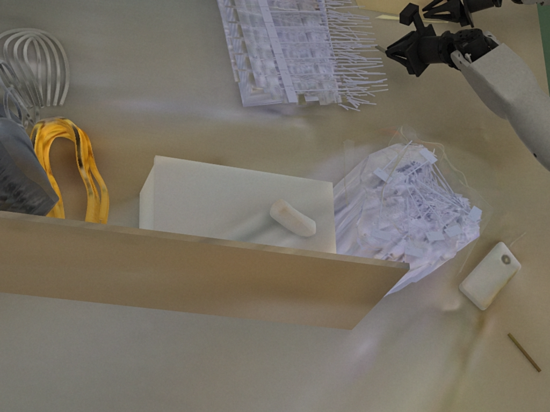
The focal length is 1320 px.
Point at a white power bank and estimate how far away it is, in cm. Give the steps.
Position in the image: (481, 291)
Edge pixels: (478, 264), (504, 287)
Span in the image = √((504 − 478)² + (287 − 264)²) = 35 px
True span ≈ 7.0 cm
Depth = focal length × true span ÷ span in the image = 1320 × 7.0 ÷ 35 = 264.0 cm
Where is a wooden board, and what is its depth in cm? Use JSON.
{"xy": [223, 267], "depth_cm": 227.9}
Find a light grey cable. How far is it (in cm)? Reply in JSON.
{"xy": [19, 99], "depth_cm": 247.7}
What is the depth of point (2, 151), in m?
2.347
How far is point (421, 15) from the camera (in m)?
2.958
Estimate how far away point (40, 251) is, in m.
2.208
